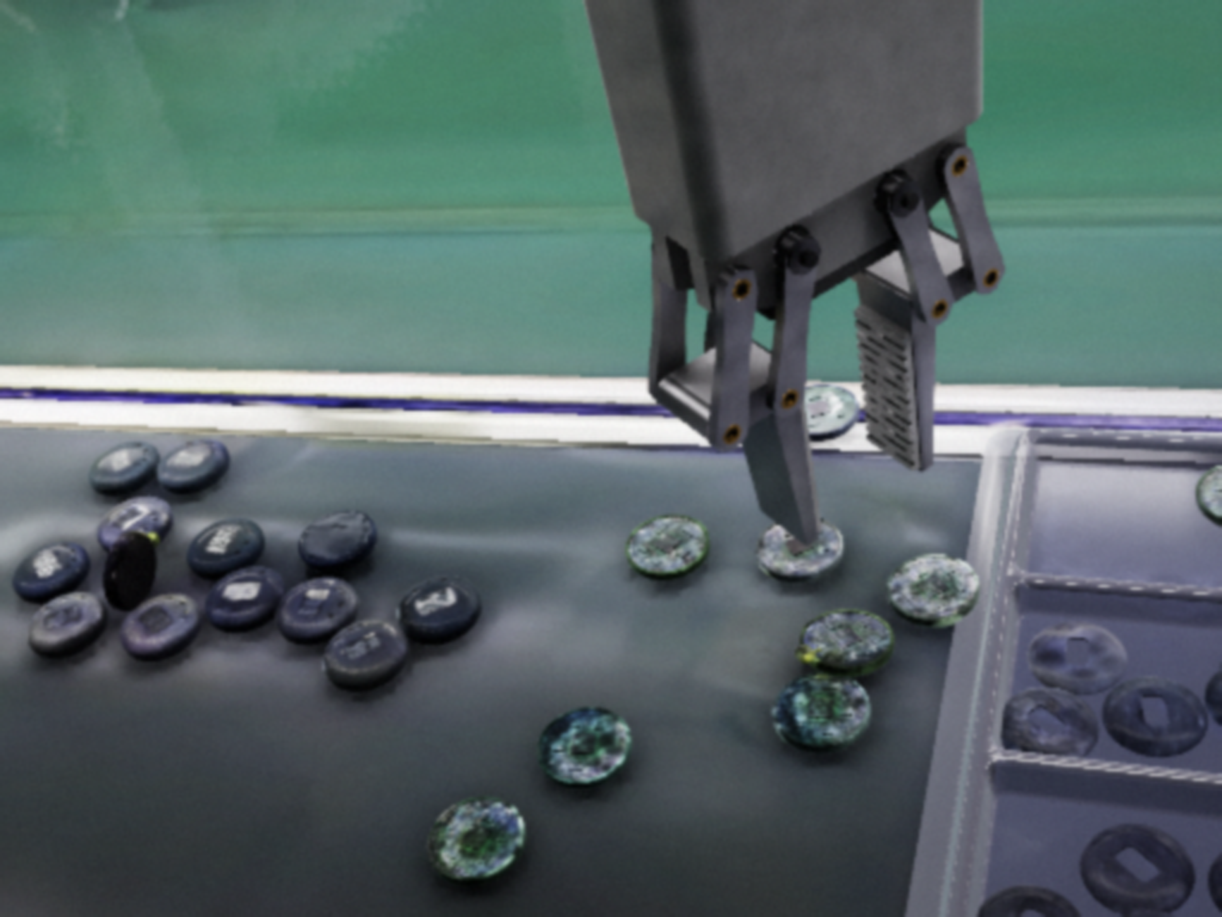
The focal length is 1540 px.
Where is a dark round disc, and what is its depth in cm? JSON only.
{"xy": [1013, 715], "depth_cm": 43.8}
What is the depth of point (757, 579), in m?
0.51
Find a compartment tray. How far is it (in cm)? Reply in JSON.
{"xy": [1125, 528], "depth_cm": 48.7}
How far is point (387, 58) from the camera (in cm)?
86.1
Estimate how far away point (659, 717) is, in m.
0.47
